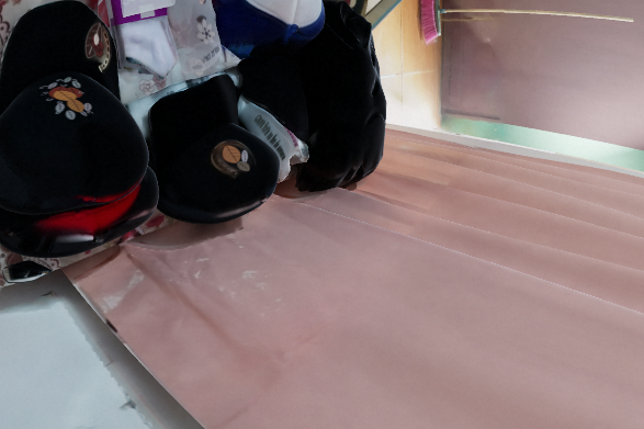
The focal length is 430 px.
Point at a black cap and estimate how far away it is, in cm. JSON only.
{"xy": [216, 168], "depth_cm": 59.4}
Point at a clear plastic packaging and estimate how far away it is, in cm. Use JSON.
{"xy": [188, 25], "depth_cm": 58.5}
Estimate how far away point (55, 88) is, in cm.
44.0
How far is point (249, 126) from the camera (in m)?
0.682
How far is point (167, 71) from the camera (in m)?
0.585
